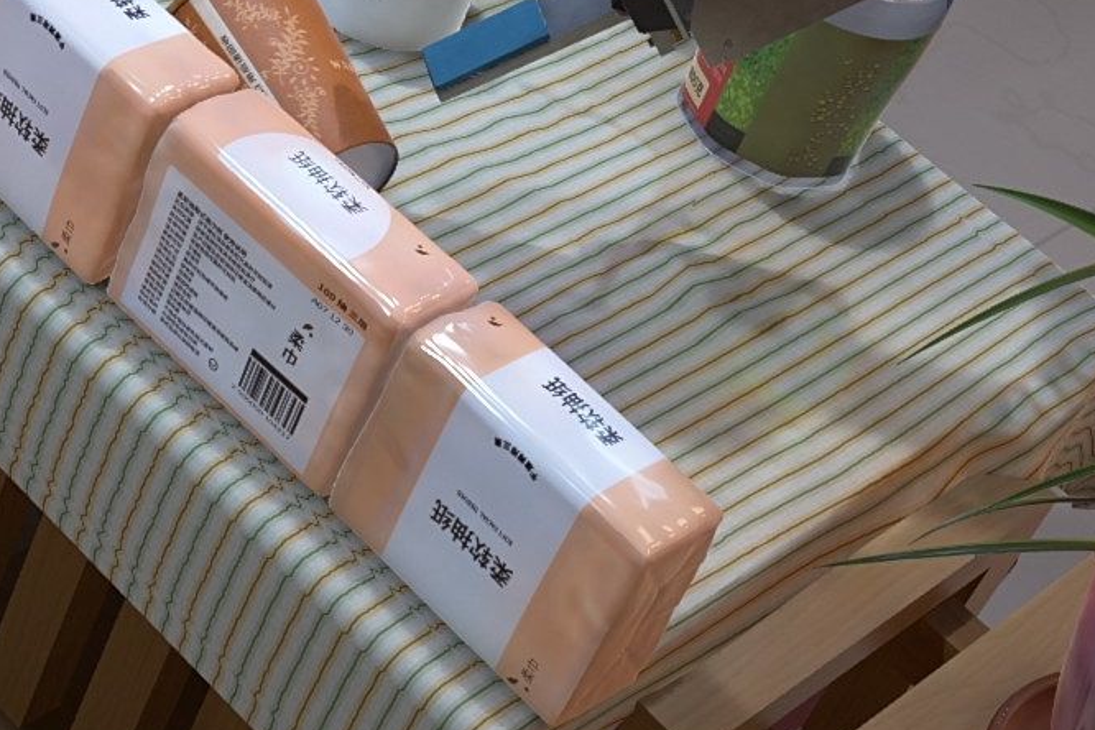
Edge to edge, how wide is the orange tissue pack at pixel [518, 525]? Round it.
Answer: ~12 centimeters
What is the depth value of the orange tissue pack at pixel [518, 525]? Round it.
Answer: ~100 centimeters
